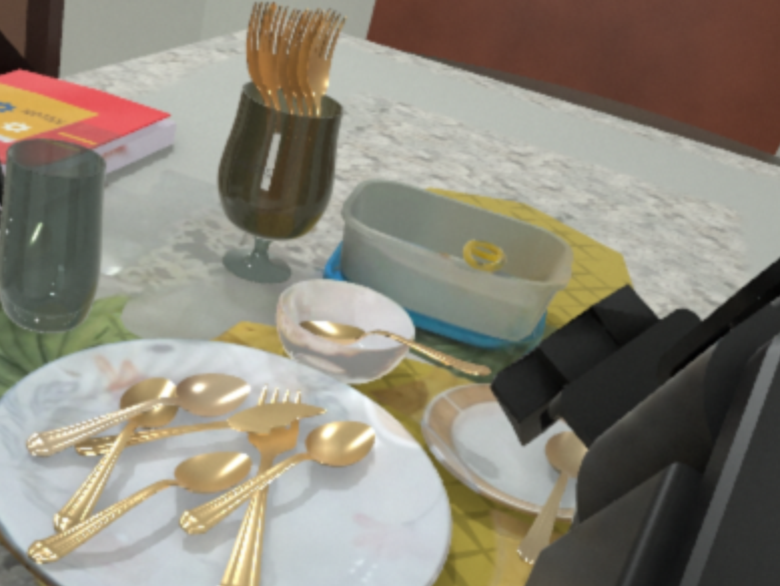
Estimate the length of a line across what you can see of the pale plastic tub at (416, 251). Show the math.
Actual size ≈ 17.1 cm
Edges: (344, 224), (555, 294)
Size in pixels = √((555 - 344)² + (294 - 224)²) = 222 px
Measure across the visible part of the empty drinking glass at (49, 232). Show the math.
Actual size ≈ 12.5 cm
Edges: (45, 332), (54, 140)
Size in pixels = √((54 - 45)² + (332 - 140)²) = 192 px
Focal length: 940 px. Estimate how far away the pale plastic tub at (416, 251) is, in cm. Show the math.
Depth = focal length · actual size / size in pixels = 940 · 17.1 / 222 = 72.4 cm
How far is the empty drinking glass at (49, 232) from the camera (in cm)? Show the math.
Depth = focal length · actual size / size in pixels = 940 · 12.5 / 192 = 61.2 cm
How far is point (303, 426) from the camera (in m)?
0.598
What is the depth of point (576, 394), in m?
0.331
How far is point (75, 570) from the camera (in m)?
0.445
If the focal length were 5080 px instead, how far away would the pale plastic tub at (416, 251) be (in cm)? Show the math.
Depth = focal length · actual size / size in pixels = 5080 · 17.1 / 222 = 391.3 cm
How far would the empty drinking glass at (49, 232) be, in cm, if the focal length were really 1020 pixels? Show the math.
Depth = focal length · actual size / size in pixels = 1020 · 12.5 / 192 = 66.4 cm
